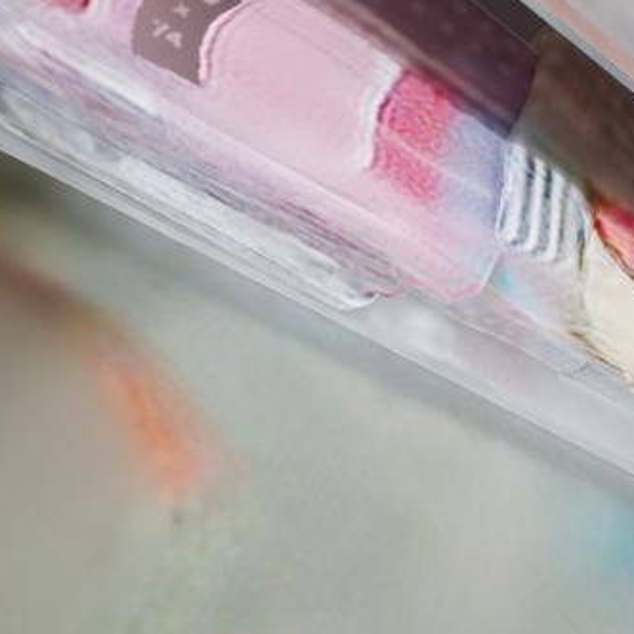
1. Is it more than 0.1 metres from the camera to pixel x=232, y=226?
yes
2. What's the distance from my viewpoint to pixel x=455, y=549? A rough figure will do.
0.53 metres
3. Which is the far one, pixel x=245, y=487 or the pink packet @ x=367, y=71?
pixel x=245, y=487
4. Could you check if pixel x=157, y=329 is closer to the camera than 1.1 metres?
yes
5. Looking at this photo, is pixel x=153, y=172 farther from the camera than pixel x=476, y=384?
no
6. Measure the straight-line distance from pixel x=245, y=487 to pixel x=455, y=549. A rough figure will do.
0.27 metres
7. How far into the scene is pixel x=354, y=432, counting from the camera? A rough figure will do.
0.51 metres
